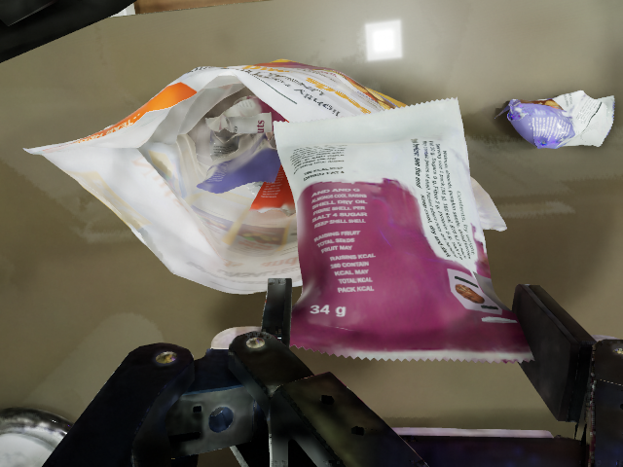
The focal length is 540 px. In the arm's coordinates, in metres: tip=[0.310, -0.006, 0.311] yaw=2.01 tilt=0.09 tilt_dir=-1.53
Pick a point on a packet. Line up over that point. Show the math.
Packet: pixel (253, 150)
Going straight down, the gripper lands at: (366, 153)
Gap right in the picture ≈ -0.097 m
Gap up in the picture ≈ 0.005 m
Picture right, in the arm's axes = (cos(yaw), sin(yaw)) = (cos(2.01), sin(2.01)) = (-0.425, 0.905)
Picture up, in the arm's axes = (-sin(yaw), cos(yaw)) = (-0.905, -0.425)
Move = gap right · picture right + gap up · picture up = -0.097 · (-0.425, 0.905) + 0.005 · (-0.905, -0.425) = (0.037, -0.090) m
Target = tip + move = (0.310, -0.006) + (0.037, -0.090) = (0.347, -0.096) m
Distance to move = √(0.037² + (-0.090)²) = 0.097 m
Already lined up (within 0.02 m)? 0.097 ≥ 0.02, so no
